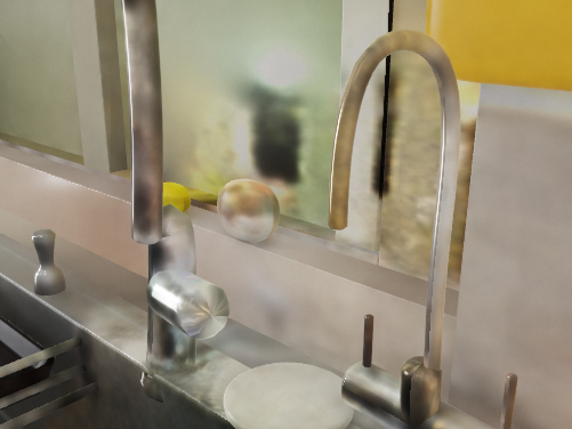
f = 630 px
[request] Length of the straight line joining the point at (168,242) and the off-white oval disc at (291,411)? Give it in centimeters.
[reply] 14.6 centimetres.
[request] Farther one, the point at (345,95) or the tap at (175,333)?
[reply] The tap at (175,333).
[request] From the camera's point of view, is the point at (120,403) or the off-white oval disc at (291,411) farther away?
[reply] The point at (120,403).
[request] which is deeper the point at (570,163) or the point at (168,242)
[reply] The point at (168,242).
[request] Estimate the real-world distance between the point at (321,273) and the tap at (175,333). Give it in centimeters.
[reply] 12.1 centimetres.
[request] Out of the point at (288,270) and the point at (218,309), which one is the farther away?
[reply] The point at (288,270).
